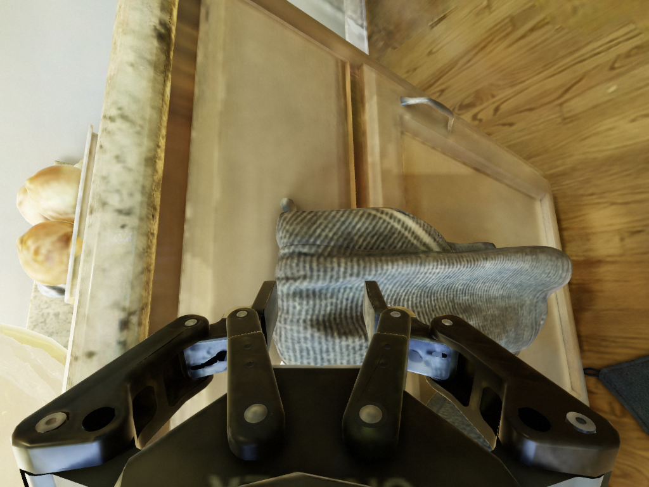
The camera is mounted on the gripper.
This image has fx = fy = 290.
- left-right and up-down from the gripper axis to point (487, 191): 26.4cm right, 3.0cm up
- the golden-brown round food @ (45, 261) horizontal side vs hand: Left
- point (438, 137) left/right of gripper: Right
